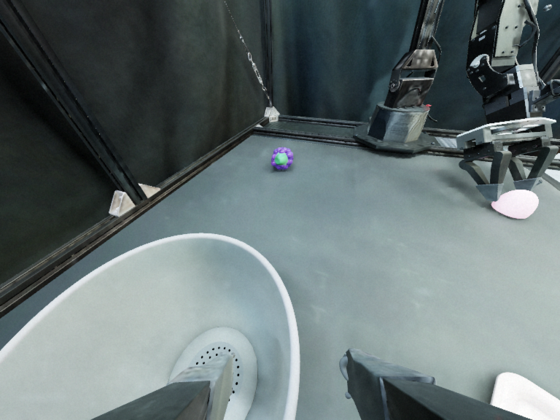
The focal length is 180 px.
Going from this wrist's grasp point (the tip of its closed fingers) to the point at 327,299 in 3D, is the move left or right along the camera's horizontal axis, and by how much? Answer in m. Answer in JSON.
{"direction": "right", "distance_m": 0.048}

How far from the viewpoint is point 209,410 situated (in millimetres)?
47

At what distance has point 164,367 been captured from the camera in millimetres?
142

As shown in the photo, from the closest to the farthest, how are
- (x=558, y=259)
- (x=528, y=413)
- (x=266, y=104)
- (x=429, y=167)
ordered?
(x=528, y=413), (x=558, y=259), (x=429, y=167), (x=266, y=104)

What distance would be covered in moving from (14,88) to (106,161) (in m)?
0.107

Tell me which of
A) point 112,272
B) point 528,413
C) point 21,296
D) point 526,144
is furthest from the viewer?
point 526,144

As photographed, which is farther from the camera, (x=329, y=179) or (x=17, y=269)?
(x=329, y=179)

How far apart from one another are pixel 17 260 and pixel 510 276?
58.7 cm

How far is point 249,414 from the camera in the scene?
0.126m

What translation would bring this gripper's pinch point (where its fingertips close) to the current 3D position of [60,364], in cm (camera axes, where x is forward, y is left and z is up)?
(1.4, 11.3, -1.5)

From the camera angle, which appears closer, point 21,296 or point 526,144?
point 21,296

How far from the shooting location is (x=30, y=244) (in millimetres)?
212

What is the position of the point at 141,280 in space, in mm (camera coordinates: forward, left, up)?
(119, 93, -47)

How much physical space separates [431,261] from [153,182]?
474 mm

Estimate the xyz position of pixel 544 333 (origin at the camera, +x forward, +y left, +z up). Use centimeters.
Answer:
(16.9, -25.4, -11.9)

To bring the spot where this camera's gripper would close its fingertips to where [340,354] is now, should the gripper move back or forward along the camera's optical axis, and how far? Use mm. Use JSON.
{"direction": "forward", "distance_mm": 84}

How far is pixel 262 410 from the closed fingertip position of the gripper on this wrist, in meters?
0.085

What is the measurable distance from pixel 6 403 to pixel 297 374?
4.57 inches

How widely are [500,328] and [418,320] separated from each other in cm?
7.7

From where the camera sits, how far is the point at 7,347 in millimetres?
73

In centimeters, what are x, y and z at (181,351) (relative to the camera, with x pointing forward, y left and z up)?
(15.3, 8.6, -12.4)

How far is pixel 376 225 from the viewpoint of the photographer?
27.7 cm

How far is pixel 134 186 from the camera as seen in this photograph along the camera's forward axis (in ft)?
0.909

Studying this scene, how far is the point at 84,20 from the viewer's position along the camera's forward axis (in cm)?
22.4

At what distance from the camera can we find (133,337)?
12.4cm

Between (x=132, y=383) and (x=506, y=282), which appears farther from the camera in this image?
(x=506, y=282)

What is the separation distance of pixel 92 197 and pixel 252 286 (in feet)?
0.968
